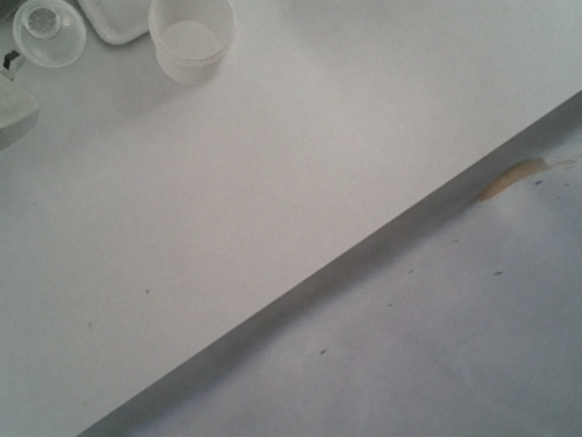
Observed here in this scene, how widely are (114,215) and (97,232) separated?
3.1cm

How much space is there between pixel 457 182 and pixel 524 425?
78.0 centimetres

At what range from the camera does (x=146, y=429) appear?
0.823 metres

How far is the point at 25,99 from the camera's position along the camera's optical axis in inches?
25.66

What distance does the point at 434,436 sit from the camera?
1.378 feet

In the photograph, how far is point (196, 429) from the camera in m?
0.723

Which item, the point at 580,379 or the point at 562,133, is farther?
the point at 562,133

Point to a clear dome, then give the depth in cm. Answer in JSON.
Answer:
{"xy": [47, 48], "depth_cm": 74.3}

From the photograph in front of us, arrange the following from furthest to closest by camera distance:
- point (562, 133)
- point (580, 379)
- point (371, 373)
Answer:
point (562, 133) > point (371, 373) > point (580, 379)

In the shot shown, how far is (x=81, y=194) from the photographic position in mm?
799

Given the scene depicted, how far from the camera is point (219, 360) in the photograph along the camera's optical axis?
0.950m

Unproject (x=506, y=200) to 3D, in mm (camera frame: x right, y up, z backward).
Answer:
(286, 23, -805)

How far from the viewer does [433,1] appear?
0.891 m

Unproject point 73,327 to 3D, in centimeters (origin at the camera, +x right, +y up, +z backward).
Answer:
(-28.7, -14.3, -79.8)

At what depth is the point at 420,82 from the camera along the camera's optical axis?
2.912 feet

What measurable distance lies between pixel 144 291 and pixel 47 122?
0.256 metres

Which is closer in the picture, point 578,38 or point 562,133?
point 578,38

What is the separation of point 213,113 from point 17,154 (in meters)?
0.259
